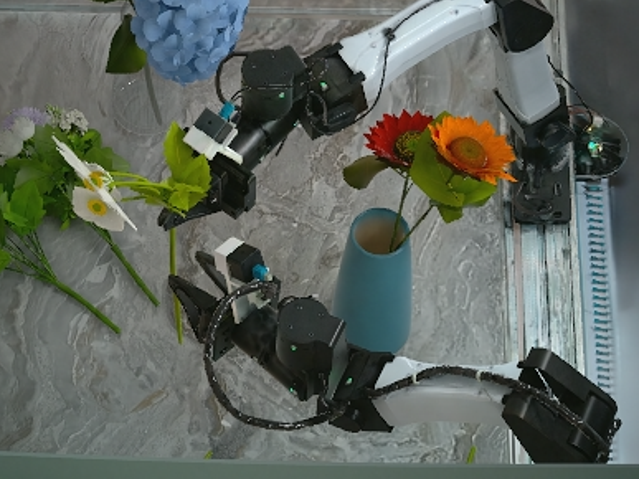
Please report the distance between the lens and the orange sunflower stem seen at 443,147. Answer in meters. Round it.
4.6 m

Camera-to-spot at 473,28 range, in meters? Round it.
4.7 m

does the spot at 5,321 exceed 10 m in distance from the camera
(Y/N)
N

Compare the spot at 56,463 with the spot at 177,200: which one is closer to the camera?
The spot at 56,463

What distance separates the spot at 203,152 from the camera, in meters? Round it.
4.5 m

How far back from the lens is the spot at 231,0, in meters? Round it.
4.7 m

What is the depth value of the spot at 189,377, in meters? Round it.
4.9 m

